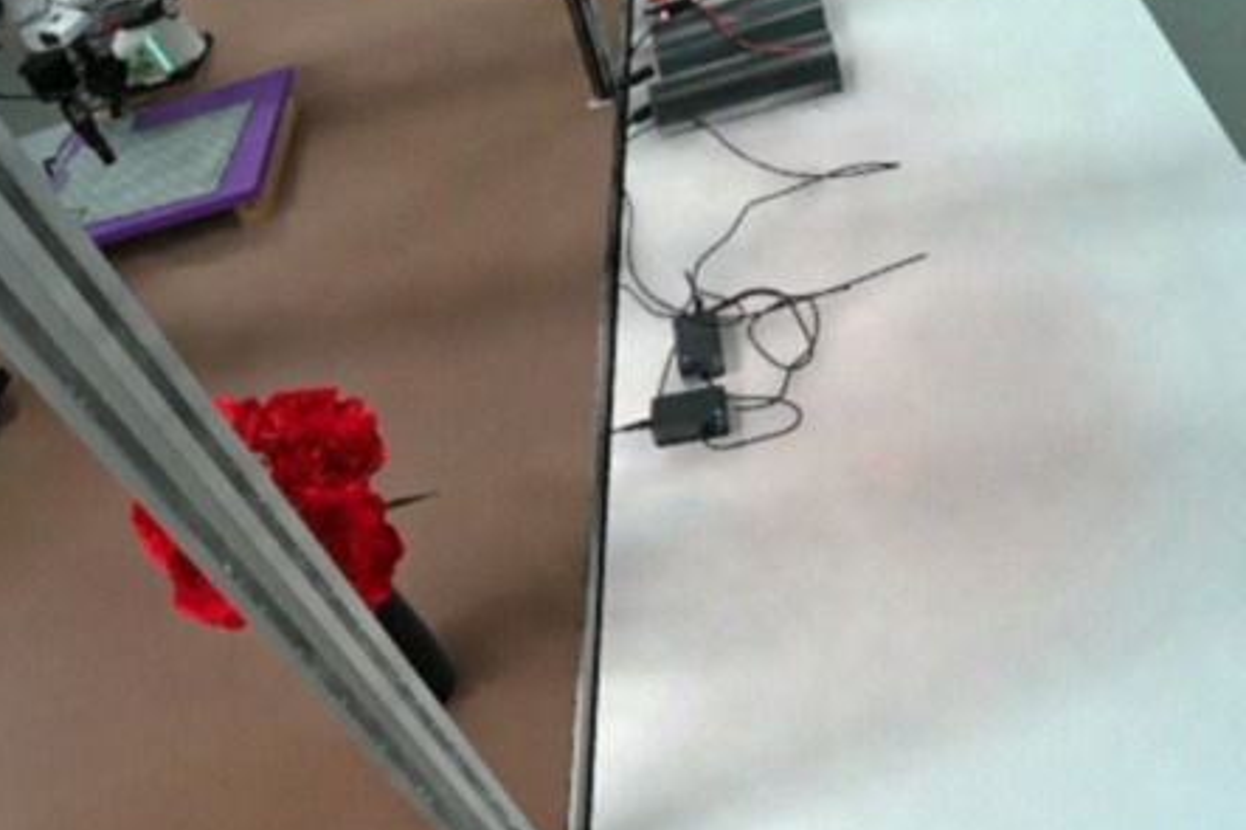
In real life, the power supply at (x=808, y=80) is about 0.9 feet long.
The estimated depth of the power supply at (x=808, y=80) from the camera is 5.0 feet.
By my estimate, the board at (x=248, y=173) is 5.8 feet from the camera.
